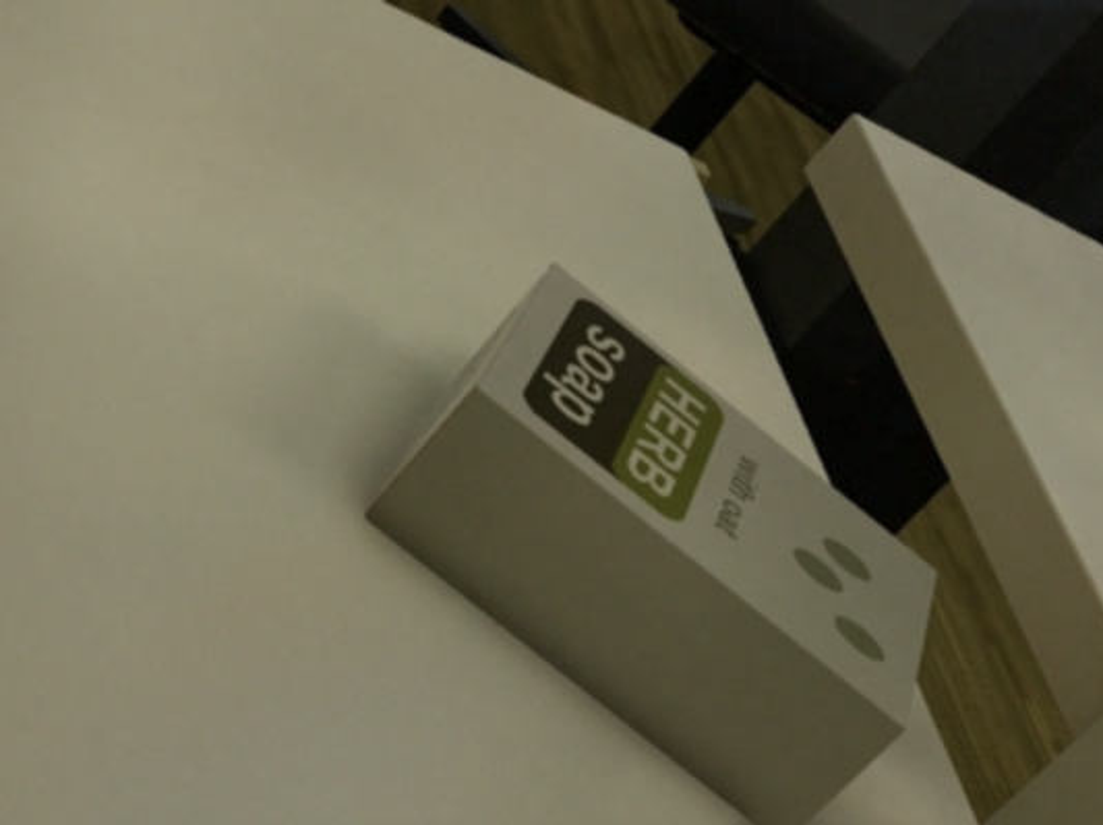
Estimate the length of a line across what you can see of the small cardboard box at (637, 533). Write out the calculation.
Real size ≈ 12.0 cm
Edge pixels: (450, 382), (893, 741)
Apparent size = √((893 - 450)² + (741 - 382)²) = 570 px
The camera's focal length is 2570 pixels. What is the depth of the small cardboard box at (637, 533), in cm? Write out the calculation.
Depth = focal length × real size / apparent size = 2570 × 12.0 / 570 = 54.1 cm
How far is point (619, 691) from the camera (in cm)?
55.0
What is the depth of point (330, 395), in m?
0.571
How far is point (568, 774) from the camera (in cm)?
52.7
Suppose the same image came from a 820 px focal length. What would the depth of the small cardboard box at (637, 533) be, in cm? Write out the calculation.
Depth = focal length × real size / apparent size = 820 × 12.0 / 570 = 17.3 cm
